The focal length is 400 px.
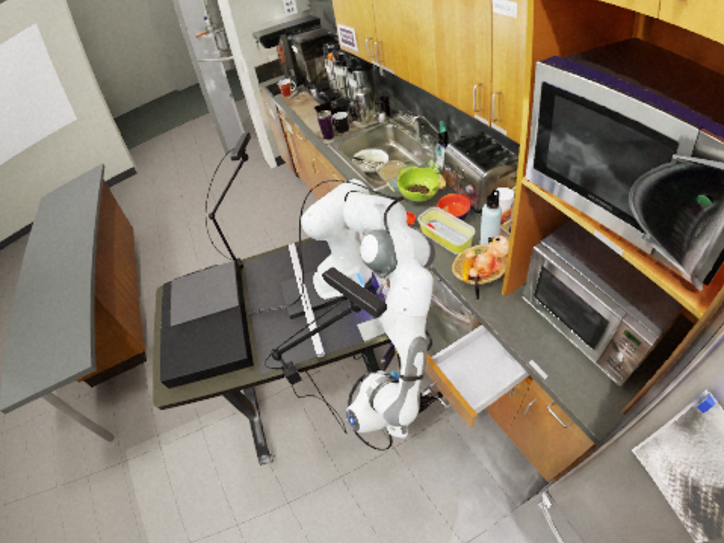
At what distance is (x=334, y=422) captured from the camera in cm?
204.3

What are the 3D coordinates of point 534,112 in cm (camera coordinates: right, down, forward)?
(38.6, -34.8, 79.6)

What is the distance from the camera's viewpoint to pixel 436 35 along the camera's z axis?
1.243m

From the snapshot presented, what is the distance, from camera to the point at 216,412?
2.164 metres

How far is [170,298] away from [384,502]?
4.364 ft

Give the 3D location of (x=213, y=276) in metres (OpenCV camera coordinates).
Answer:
(-0.595, 0.029, 1.558)

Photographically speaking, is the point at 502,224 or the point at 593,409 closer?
the point at 593,409

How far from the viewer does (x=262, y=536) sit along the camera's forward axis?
1675 millimetres

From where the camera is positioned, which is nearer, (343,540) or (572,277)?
(572,277)

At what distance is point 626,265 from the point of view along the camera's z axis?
3.342ft

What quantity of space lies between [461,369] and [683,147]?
1.014 meters

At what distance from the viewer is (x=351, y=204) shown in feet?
3.723

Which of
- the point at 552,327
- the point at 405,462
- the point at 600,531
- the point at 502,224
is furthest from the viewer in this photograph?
the point at 405,462

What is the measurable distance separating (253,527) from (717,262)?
2.113 m

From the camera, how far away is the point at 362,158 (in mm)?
2261

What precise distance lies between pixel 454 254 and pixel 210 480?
5.618 feet

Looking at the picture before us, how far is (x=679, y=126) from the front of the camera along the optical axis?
1.683 ft
